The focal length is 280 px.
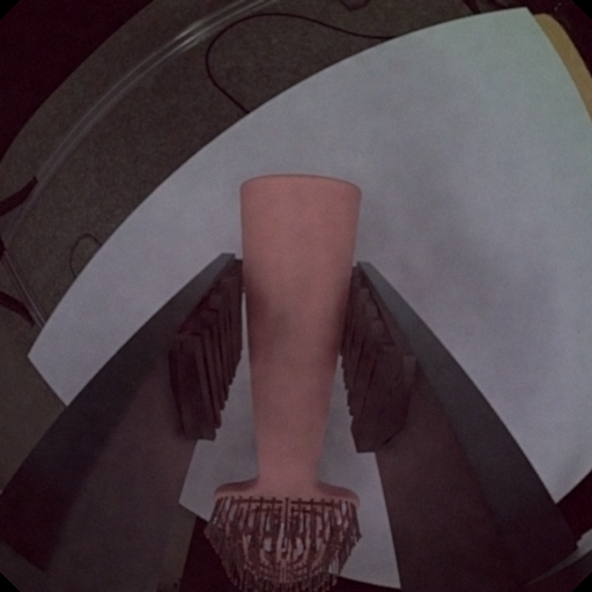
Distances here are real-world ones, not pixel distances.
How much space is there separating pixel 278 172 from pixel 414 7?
1089 millimetres

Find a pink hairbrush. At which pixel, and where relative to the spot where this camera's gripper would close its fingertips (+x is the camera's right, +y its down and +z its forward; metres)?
[291,386], offset (0.000, 0.021, -0.016)

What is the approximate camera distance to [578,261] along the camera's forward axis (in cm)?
13.9

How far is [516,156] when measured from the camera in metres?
0.119

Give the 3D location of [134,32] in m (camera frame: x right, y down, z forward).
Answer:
(-0.542, -0.883, 0.520)

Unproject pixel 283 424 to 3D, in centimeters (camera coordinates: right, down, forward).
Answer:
(-0.3, 3.4, 6.8)

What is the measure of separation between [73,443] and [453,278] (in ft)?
0.545

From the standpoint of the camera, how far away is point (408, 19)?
0.538 metres

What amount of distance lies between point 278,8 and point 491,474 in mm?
1045

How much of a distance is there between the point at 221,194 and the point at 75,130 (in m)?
0.966

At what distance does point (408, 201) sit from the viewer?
0.128 metres

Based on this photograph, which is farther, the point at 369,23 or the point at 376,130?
the point at 369,23

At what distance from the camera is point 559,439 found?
0.202 metres

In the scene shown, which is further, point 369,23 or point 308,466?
point 369,23

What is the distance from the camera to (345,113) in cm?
11.5

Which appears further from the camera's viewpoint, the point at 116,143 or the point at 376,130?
the point at 116,143

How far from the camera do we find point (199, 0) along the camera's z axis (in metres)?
0.501

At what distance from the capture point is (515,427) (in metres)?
0.182
